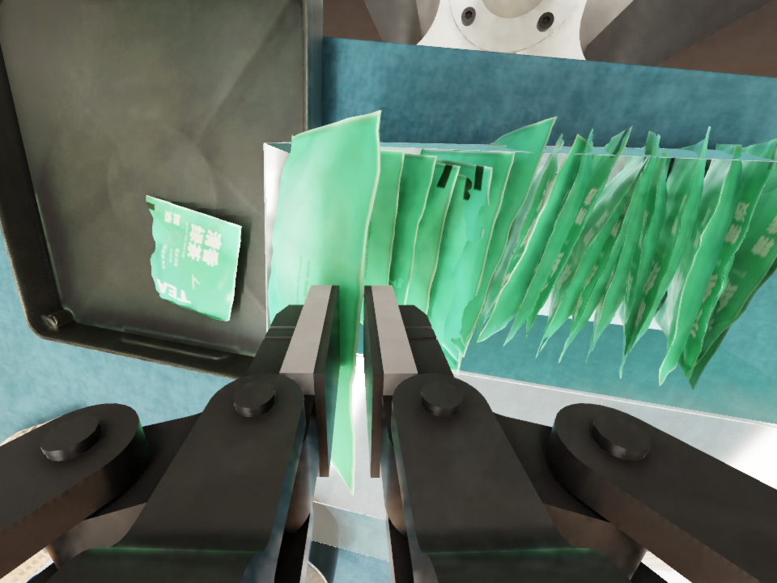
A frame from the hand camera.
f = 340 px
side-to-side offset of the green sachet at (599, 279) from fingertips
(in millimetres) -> Maybe 102 mm to the right.
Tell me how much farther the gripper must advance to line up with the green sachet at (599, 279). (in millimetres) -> About 59 mm along the axis.
